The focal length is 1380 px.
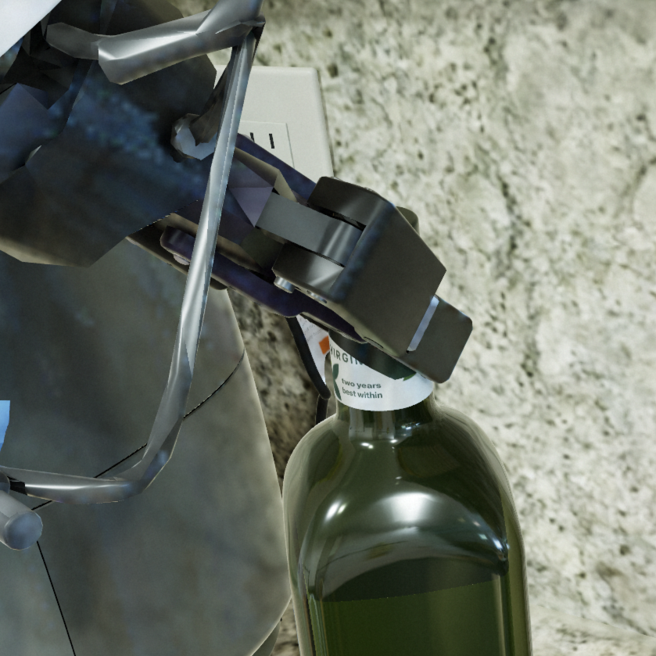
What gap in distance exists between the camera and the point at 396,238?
0.33 metres

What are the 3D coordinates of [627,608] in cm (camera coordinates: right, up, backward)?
(15.5, -14.5, -71.8)

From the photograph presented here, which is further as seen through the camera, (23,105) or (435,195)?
(435,195)

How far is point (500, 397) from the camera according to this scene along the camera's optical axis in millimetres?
705

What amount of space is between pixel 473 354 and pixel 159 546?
18.6 cm

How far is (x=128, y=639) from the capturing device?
0.64 metres

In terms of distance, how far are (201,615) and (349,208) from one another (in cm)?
39.1

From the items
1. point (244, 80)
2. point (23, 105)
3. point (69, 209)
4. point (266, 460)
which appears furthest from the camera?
point (266, 460)

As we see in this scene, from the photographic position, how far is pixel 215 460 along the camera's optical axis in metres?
0.67

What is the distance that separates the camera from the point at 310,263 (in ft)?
1.06

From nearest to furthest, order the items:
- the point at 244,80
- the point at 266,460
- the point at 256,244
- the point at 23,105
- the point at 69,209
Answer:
the point at 244,80 → the point at 23,105 → the point at 69,209 → the point at 256,244 → the point at 266,460

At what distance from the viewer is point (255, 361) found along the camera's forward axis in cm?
80.1

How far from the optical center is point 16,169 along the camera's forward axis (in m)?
0.30

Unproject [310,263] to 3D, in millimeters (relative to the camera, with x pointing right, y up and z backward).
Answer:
(-4, 15, -322)

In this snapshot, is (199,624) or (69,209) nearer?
(69,209)

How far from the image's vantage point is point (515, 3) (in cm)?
60.2

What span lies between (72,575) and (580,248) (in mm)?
273

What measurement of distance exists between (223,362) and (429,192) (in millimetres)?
130

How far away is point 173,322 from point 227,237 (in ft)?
1.04

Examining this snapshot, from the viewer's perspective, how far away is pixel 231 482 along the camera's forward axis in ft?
2.23

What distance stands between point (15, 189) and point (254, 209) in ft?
0.18

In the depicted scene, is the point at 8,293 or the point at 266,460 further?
the point at 266,460

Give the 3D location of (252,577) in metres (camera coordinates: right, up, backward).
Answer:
(-0.038, -0.125, -0.698)
